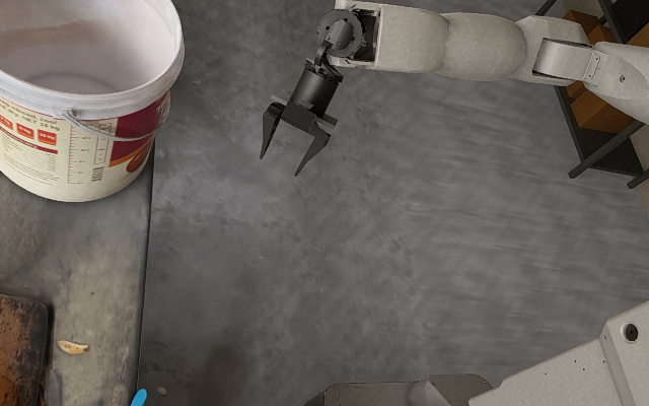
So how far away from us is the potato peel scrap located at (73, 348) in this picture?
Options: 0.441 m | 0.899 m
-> 0.899 m
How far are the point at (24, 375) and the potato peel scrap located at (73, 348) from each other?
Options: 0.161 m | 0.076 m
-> 0.076 m
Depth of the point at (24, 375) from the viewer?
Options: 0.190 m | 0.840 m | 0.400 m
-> 0.840 m
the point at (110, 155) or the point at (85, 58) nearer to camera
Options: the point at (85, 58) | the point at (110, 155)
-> the point at (110, 155)
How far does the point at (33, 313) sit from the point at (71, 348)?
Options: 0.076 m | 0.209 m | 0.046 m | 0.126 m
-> 0.076 m
